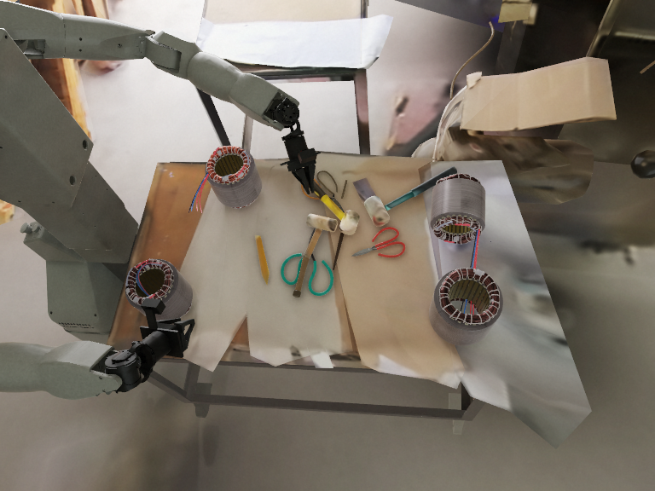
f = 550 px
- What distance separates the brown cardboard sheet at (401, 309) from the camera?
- 148 cm
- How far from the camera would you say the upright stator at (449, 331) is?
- 133 cm
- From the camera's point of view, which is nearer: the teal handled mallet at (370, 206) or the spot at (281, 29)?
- the teal handled mallet at (370, 206)
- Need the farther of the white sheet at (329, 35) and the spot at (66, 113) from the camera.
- the white sheet at (329, 35)
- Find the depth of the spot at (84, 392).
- 110 cm
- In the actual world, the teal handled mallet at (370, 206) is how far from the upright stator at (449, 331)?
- 44 cm
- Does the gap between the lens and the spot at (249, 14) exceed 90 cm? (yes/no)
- yes
